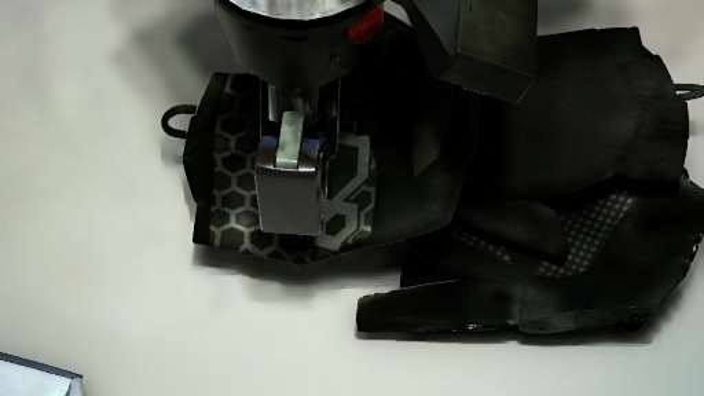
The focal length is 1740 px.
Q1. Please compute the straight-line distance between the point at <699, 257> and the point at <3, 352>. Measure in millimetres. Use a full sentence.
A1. From the point at <699, 257> to the point at <3, 352> it is 350 mm.

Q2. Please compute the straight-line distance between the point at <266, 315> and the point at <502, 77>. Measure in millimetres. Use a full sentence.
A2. From the point at <266, 315> to the point at <502, 77> it is 226 mm.

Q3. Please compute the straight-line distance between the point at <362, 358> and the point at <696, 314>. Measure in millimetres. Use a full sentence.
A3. From the point at <362, 358> to the point at <696, 314> it is 168 mm.

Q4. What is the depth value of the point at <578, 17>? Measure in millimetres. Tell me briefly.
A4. The point at <578, 17> is at a depth of 963 mm.

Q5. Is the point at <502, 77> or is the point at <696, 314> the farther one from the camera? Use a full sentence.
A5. Depth comparison of the point at <502, 77> and the point at <696, 314>: the farther is the point at <696, 314>.

